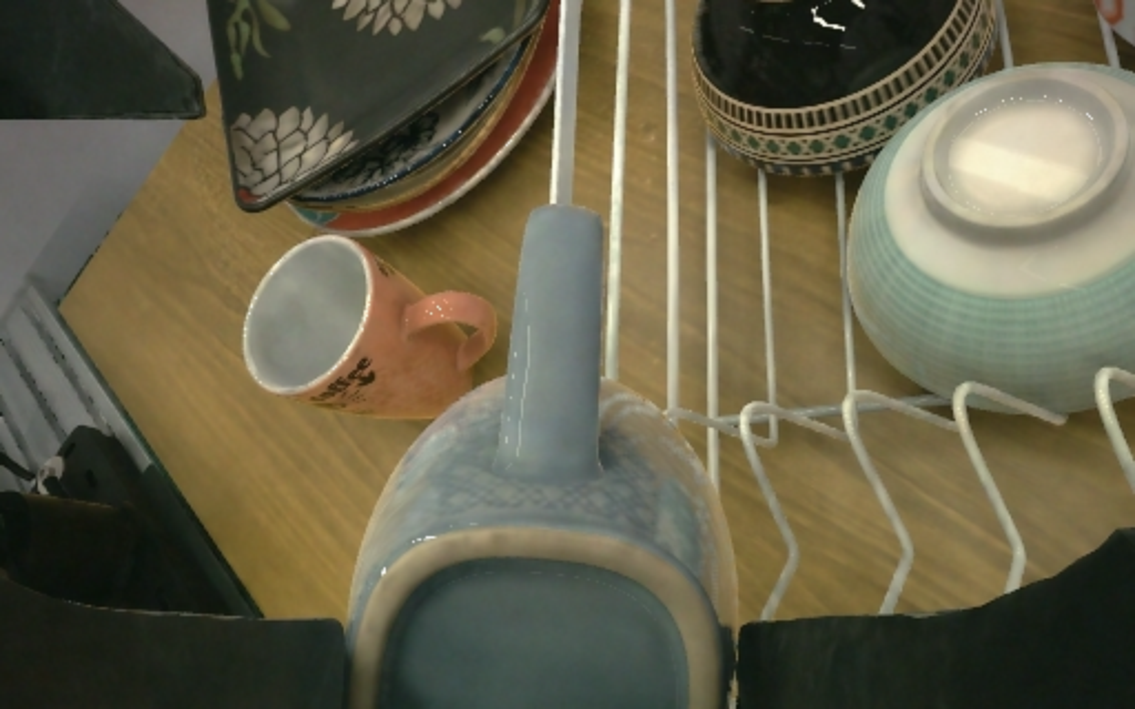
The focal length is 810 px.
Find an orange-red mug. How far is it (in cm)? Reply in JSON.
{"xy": [371, 362], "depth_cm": 31.8}
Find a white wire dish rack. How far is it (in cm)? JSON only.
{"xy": [672, 410], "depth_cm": 24.0}
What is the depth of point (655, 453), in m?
0.123
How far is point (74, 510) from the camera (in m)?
0.421
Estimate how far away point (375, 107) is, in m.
0.414
